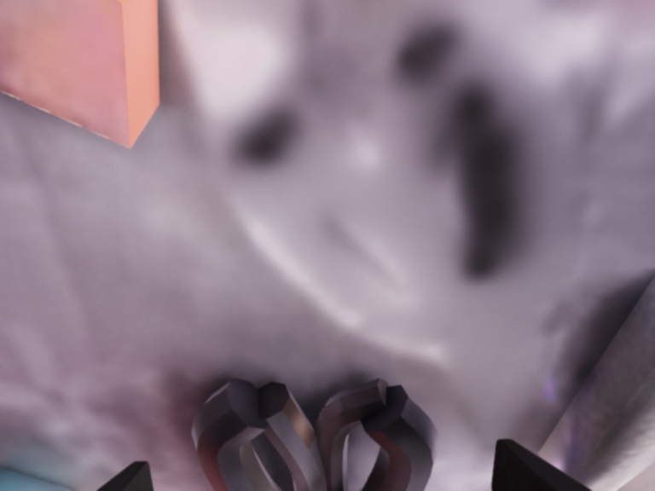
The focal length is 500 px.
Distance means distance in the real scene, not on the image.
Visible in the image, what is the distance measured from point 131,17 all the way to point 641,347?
0.115m

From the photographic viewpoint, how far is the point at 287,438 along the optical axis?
0.119 metres

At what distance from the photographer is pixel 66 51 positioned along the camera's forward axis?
6.0 centimetres

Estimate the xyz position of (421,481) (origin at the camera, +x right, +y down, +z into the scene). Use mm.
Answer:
(22, 55, 117)

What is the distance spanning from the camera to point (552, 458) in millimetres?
138

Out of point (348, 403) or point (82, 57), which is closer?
point (82, 57)

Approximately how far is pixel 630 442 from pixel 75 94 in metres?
0.137

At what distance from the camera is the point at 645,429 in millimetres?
118

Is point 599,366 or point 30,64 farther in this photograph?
point 599,366

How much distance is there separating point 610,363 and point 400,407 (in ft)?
0.170

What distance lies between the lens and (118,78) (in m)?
0.062

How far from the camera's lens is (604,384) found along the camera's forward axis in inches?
4.72

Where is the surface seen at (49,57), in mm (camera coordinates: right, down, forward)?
(-33, -23, 61)

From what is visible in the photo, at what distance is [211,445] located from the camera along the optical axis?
0.113m

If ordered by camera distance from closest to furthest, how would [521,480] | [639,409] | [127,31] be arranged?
[127,31] < [521,480] < [639,409]

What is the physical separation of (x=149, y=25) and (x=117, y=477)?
80 mm

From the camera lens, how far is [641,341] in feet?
0.358
